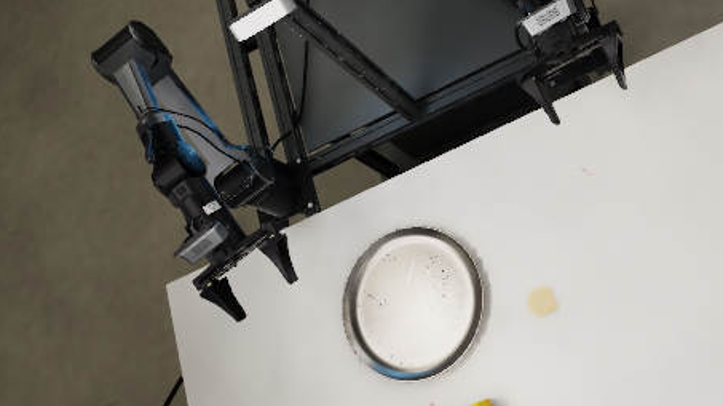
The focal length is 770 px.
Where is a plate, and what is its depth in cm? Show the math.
Position in the image: (402, 301)
Endpoints: (412, 225), (412, 381)
Size in pixels = 381 - 225 = 156 px
Physical size ≈ 26.5 cm
Distance from the camera = focal length * physical size / size in pixels = 770 * 26.5 / 156 = 130.8 cm
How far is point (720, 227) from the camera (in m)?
1.170
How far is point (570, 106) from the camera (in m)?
1.311
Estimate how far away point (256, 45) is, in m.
1.649
